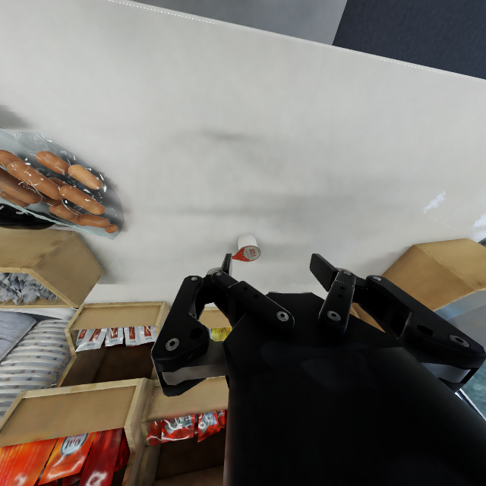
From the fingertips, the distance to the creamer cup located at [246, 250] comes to 4.3 cm.
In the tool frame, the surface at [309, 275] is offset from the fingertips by 11.5 cm right, 10.6 cm down and 12.0 cm forward.
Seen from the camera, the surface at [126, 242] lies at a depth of 21.1 cm.
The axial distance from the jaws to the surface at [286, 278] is 11.7 cm.
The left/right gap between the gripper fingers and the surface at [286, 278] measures 6.5 cm right.
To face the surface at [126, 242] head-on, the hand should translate 20.0 cm left and 0.1 cm up.
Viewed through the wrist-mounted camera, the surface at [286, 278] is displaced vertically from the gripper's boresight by 11.2 cm down.
